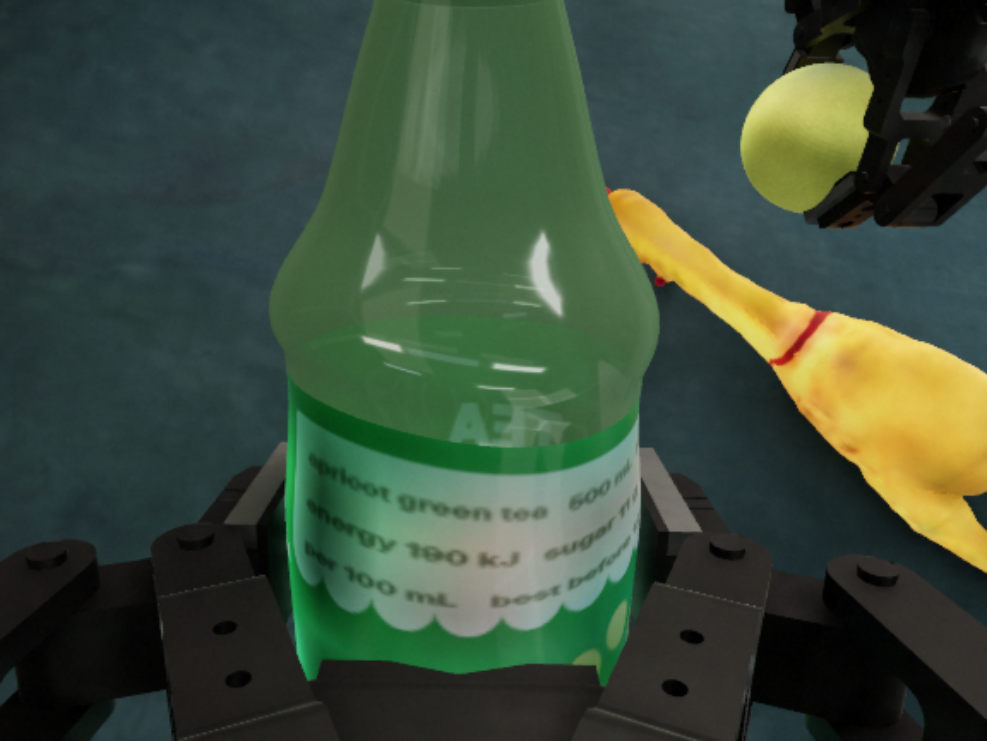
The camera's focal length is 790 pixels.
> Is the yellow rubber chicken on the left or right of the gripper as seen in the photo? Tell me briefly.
Right, I think.
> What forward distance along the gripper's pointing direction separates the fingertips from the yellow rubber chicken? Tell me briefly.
8.6 inches in the pointing direction.
